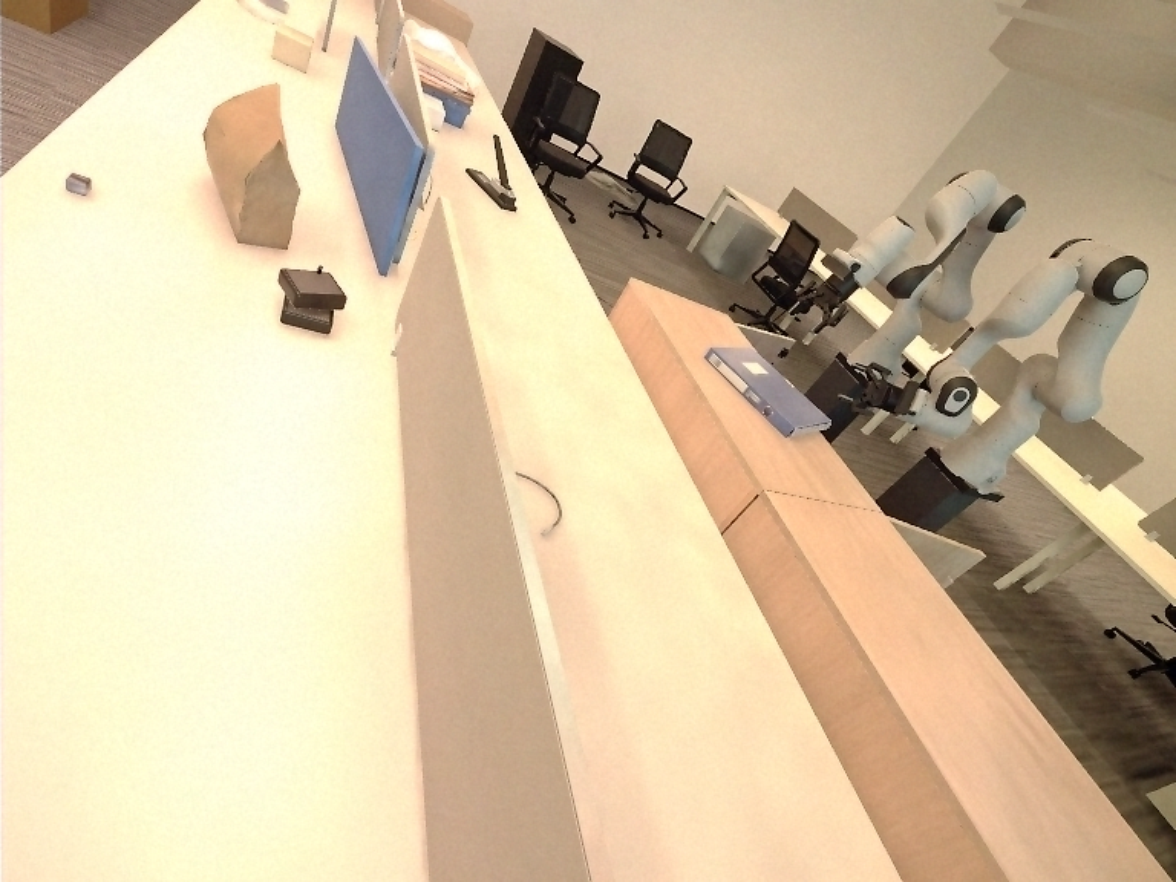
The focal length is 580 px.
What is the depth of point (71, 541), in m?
0.66
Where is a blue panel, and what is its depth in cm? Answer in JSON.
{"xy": [380, 176], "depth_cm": 145.6}
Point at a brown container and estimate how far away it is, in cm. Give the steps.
Pixel: (245, 150)
Edge pixels: (238, 95), (267, 247)
Span in pixels = sqrt((267 - 238)^2 + (247 - 95)^2) = 155 px
Physical span ≈ 33.7 cm
Depth = focal length * physical span / span in pixels = 580 * 33.7 / 155 = 126.1 cm
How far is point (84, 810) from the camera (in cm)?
50.8
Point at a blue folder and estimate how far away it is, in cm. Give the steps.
Pixel: (780, 397)
Edge pixels: (719, 347), (811, 431)
Span in pixels = sqrt((811 - 719)^2 + (431 - 347)^2) = 125 px
Physical span ≈ 33.2 cm
Depth = focal length * physical span / span in pixels = 580 * 33.2 / 125 = 154.0 cm
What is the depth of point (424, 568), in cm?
76.4
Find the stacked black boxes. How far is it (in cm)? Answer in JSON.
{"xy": [308, 287], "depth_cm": 110.8}
